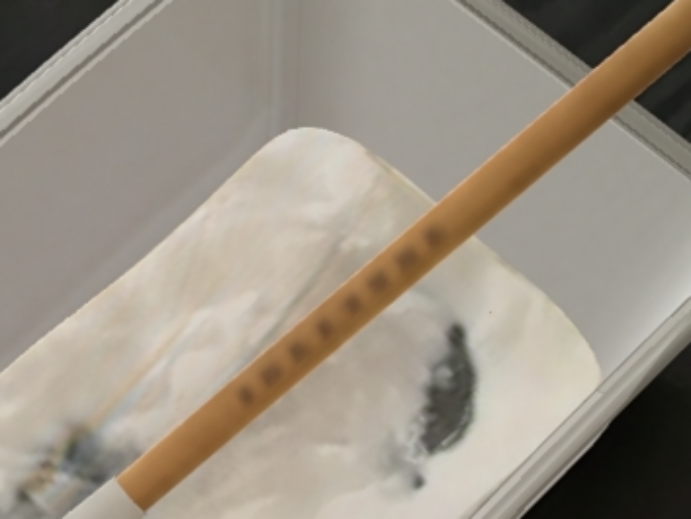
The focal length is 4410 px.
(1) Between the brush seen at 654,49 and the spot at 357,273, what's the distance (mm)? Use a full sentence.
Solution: The segment joining the brush seen at 654,49 and the spot at 357,273 has a length of 65 millimeters.
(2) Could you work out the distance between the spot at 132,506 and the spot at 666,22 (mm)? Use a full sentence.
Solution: The spot at 132,506 and the spot at 666,22 are 127 millimeters apart.
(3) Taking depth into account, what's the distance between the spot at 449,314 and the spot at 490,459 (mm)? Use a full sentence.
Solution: The straight-line distance between the spot at 449,314 and the spot at 490,459 is 31 millimeters.
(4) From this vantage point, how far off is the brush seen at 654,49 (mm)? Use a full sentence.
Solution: Looking through the camera, the brush seen at 654,49 is about 777 millimeters away.
